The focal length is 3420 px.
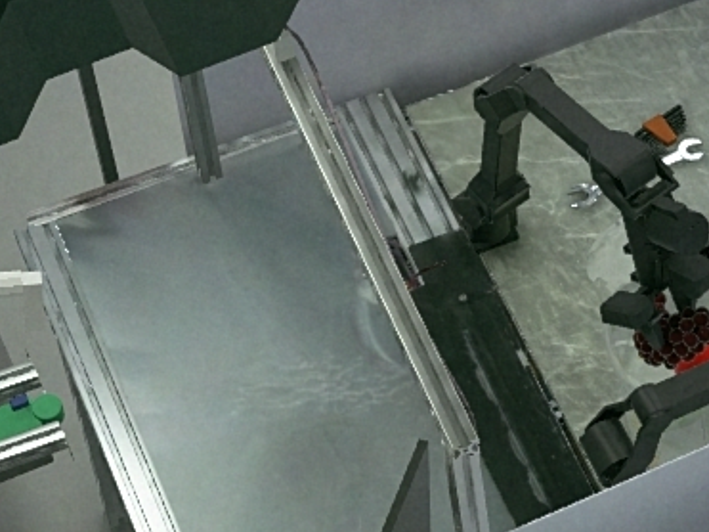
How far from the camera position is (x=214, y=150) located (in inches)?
190.13

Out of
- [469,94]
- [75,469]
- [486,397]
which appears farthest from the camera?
[75,469]

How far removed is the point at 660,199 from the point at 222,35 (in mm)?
1826

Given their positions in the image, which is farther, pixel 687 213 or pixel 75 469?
pixel 75 469

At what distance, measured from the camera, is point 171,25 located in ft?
8.18

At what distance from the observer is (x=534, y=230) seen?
4779 mm

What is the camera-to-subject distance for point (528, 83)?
435.3 centimetres

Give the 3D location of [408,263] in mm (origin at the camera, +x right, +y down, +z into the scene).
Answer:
(75, -4, 4786)

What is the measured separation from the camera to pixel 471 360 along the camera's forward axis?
15.281 ft

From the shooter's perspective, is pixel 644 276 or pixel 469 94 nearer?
pixel 644 276

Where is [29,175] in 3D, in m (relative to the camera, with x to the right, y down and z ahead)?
(-0.556, -0.155, 5.862)

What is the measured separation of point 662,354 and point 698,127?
1.948ft

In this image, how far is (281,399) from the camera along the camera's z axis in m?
4.66

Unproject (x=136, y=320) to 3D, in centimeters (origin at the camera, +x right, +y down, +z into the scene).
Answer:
(-30.3, 7.6, 475.8)

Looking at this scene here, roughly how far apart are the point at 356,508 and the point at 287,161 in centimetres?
58.9

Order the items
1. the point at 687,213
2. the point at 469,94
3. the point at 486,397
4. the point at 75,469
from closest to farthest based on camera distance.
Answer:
the point at 687,213 < the point at 486,397 < the point at 469,94 < the point at 75,469

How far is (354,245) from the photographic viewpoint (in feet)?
12.03

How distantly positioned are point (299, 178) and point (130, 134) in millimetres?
1078

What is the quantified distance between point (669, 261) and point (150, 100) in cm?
182.4

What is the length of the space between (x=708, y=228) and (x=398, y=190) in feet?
2.35

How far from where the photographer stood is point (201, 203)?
191.35 inches

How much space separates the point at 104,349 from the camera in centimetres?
473.7

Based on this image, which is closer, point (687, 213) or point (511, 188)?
point (687, 213)
